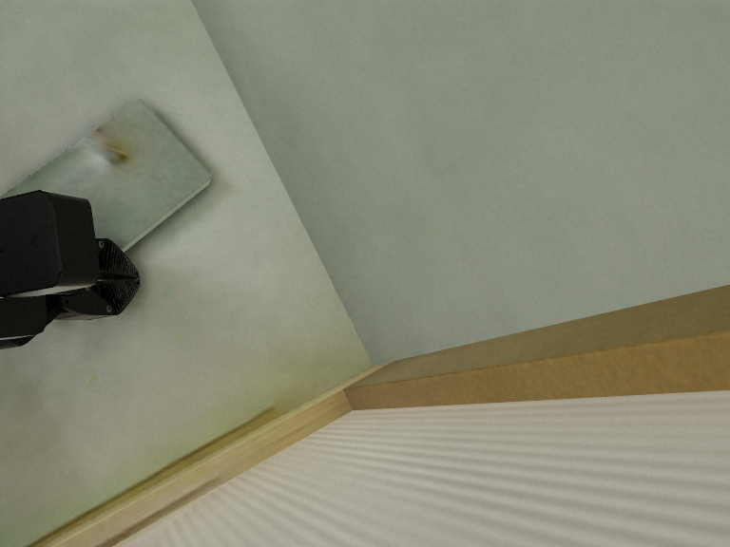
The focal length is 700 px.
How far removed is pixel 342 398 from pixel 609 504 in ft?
1.30

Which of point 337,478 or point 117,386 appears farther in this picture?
point 117,386

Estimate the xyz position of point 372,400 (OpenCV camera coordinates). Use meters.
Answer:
(0.005, 0.093, 0.511)

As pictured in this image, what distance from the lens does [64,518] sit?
529 millimetres

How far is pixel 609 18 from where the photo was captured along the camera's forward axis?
25.9 centimetres

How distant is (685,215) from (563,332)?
0.09 meters

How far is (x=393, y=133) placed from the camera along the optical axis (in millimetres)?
431

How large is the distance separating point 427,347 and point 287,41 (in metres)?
0.25

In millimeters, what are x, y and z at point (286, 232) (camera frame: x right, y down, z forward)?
(-71, -38, 632)

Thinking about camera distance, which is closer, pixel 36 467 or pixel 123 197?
pixel 36 467

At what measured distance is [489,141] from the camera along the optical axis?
35.2 cm

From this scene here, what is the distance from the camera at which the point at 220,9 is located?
0.60 meters

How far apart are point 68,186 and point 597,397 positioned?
44.9 centimetres

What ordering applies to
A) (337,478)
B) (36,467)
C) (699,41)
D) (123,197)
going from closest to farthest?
(699,41) < (337,478) < (36,467) < (123,197)

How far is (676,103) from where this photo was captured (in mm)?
250

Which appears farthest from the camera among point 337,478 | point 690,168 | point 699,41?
point 337,478

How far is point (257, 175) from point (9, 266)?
0.32 meters

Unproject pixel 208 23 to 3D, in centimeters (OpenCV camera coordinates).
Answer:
(-14.2, -22.8, 63.4)

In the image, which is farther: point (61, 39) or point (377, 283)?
point (61, 39)

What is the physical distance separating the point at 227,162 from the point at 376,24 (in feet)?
0.88

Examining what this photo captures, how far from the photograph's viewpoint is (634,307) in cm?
30.7

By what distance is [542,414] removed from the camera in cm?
28.8

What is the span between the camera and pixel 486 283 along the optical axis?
410mm
